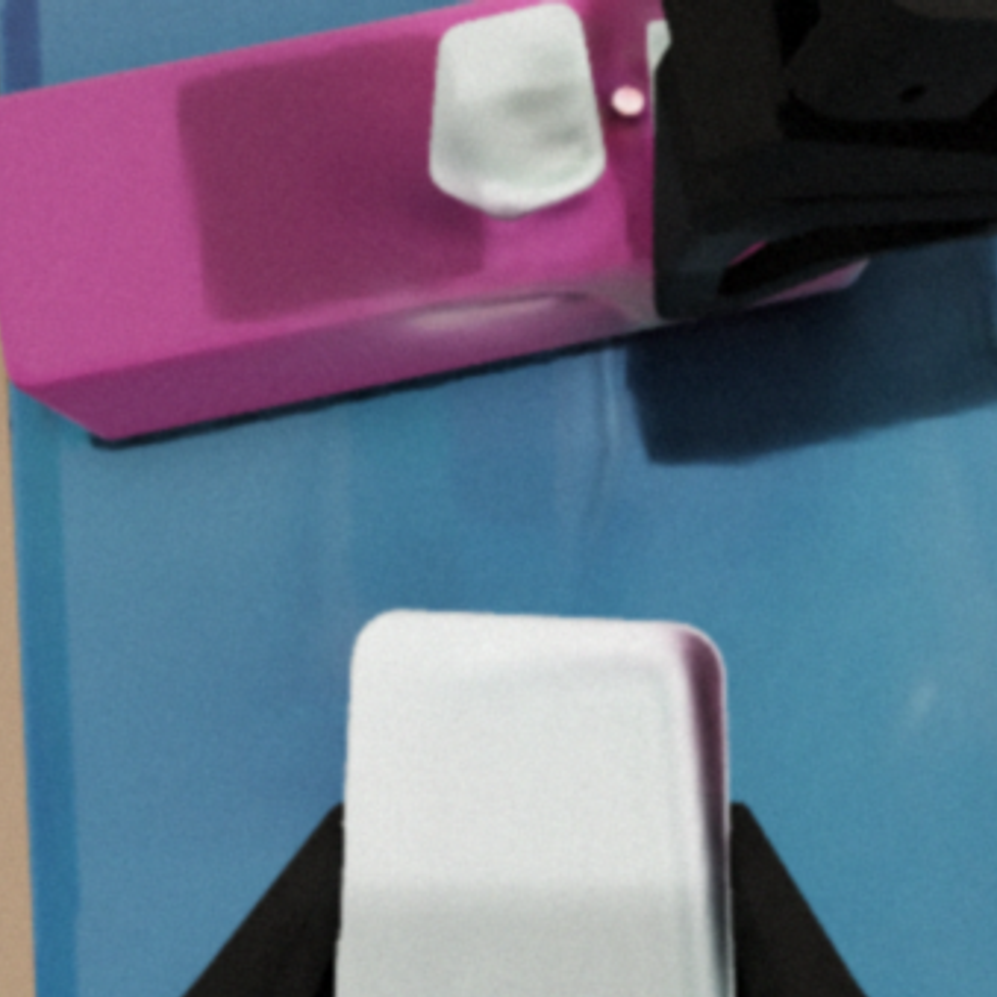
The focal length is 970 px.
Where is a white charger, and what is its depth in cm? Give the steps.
Pixel: (489, 957)
Edge pixels: (344, 870), (729, 870)
Size in the image = 729 - 344 = 385 px
Real size ≈ 4.2 cm
Depth = focal length × real size / size in the image = 970 × 4.2 / 385 = 10.6 cm
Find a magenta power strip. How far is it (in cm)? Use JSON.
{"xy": [242, 239], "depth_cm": 16.3}
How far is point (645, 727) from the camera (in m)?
0.109
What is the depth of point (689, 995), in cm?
10.4
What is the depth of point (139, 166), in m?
0.164
